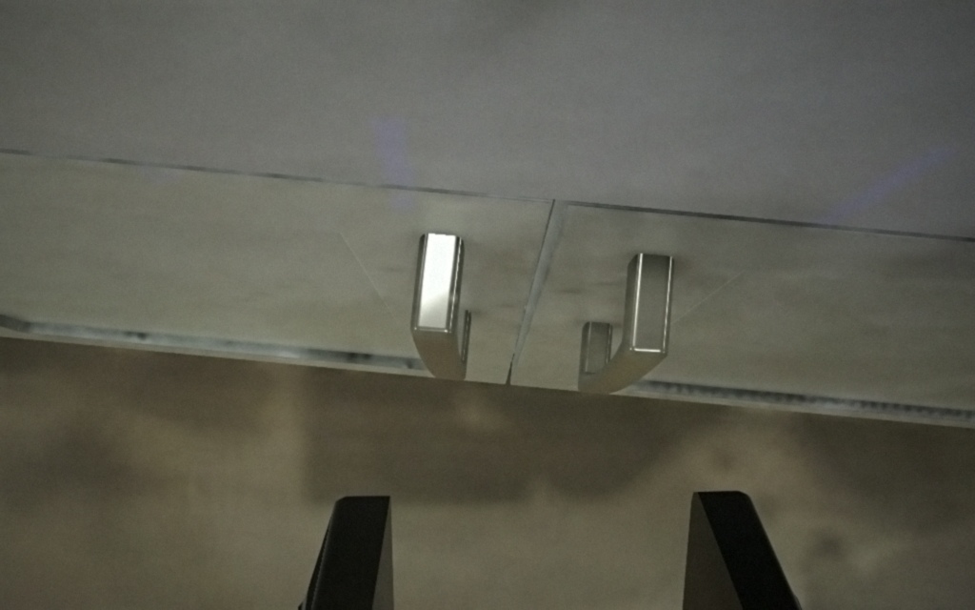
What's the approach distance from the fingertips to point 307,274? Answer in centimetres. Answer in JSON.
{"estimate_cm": 30.0}
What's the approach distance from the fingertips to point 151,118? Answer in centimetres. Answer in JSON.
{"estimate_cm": 9.3}
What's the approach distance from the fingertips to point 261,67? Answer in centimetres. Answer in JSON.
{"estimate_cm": 6.1}
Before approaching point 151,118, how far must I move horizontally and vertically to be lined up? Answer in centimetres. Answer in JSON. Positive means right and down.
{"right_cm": -7.5, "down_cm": -4.2}
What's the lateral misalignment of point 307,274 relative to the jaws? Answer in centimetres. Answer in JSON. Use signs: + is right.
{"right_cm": -8.3}
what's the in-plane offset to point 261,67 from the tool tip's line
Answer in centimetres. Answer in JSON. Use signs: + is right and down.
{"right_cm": -4.5, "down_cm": -5.6}
